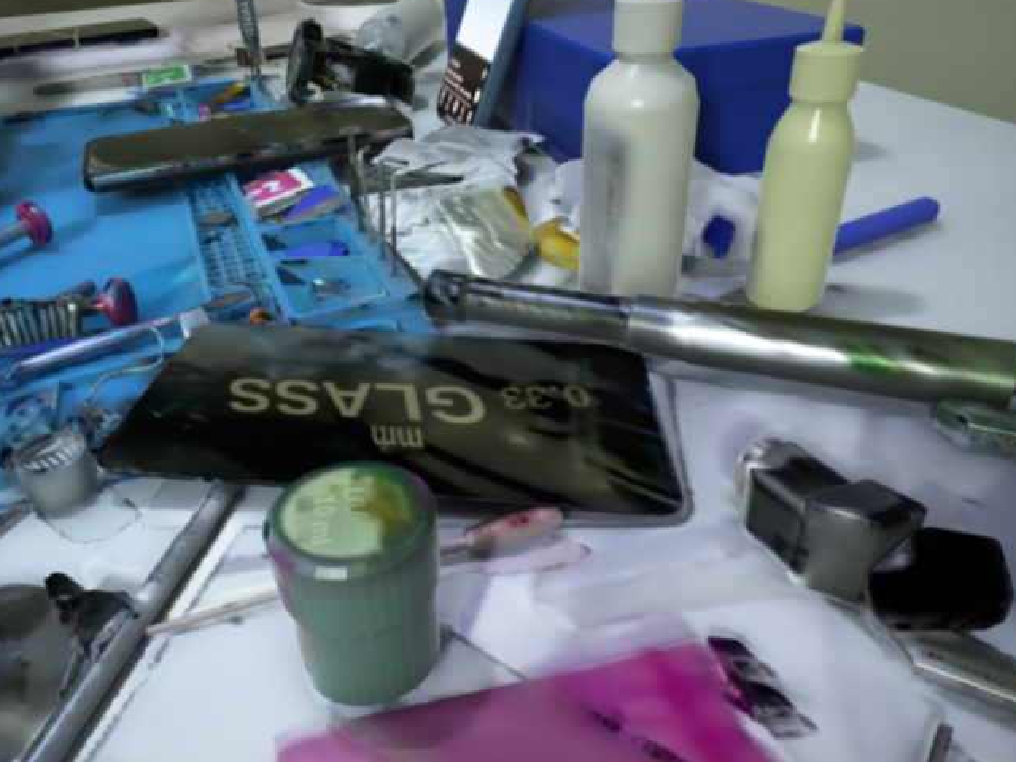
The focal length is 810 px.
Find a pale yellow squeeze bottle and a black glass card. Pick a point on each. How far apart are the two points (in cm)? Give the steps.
Pale yellow squeeze bottle: at (805, 140), depth ≈ 24.6 cm
Black glass card: at (604, 403), depth ≈ 23.1 cm
Difference across the image ≈ 10.2 cm
Depth difference = 24.6 - 23.1 = 1.5 cm
Distance = √(difference across the image² + depth difference²) = √(10.2² + 1.5²) = 10.3 cm
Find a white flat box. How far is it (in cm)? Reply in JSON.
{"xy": [161, 43], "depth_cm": 72.0}
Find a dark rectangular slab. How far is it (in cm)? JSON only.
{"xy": [34, 46], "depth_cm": 70.1}
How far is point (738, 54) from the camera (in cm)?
35.8
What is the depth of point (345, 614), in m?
0.14
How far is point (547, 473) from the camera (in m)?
0.21
